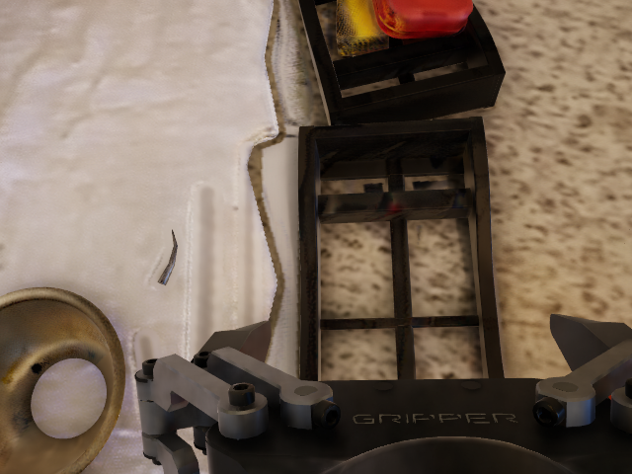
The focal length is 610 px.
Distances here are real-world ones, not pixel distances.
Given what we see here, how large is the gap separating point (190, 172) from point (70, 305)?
0.092 metres

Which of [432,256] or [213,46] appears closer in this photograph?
[432,256]

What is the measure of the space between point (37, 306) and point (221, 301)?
0.079 meters

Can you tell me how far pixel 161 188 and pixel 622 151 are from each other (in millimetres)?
229

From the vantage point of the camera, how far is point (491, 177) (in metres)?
0.298

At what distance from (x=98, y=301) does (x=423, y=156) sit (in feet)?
0.566

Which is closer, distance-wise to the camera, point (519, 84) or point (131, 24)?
point (519, 84)

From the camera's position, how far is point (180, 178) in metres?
0.308

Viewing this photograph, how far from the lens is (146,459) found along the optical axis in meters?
0.263

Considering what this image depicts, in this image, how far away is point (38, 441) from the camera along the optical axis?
0.877 feet

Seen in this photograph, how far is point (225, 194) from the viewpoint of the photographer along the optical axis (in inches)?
11.92

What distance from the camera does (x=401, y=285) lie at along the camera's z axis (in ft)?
0.919

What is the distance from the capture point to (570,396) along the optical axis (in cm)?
11.7

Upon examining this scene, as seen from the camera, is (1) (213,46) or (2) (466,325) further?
(1) (213,46)

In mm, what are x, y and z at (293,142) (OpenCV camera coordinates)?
(-12, -49, 315)

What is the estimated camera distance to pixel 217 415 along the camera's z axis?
0.413 ft

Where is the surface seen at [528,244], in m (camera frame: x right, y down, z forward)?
(0.100, 0.003, 0.285)

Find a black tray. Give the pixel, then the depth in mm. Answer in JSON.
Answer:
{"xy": [435, 144], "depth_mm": 288}
